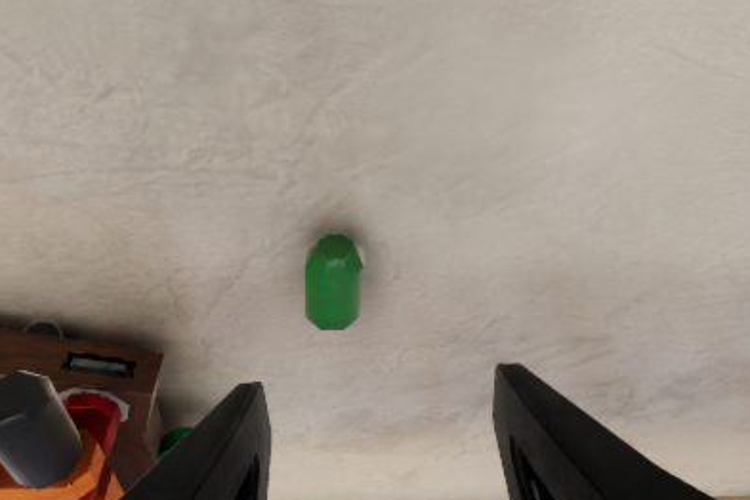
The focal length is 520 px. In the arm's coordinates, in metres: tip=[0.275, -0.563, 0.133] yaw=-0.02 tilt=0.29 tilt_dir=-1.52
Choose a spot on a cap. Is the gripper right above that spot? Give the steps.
Cap: pixel (346, 270)
Where the gripper would land: (363, 183)
Offset right in the image ~ -0.007 m
Offset up in the image ~ -0.018 m
Image right, in the arm's axes = (cos(yaw), sin(yaw)) = (cos(-0.02), sin(-0.02)) = (1.000, -0.020)
Image up, in the arm's axes = (-sin(yaw), cos(yaw)) = (0.020, 1.000)
Move = offset right * image right + offset up * image up = -0.007 * (1.000, -0.020) + (-0.018) * (0.020, 1.000) = (-0.007, -0.018) m
Goal = tip + move = (0.275, -0.563) + (-0.007, -0.018) = (0.268, -0.581) m
Distance to move = sqrt((-0.007)**2 + (-0.018)**2) = 0.019 m
Lined up (within 0.02 m)? 0.019 < 0.02, so yes
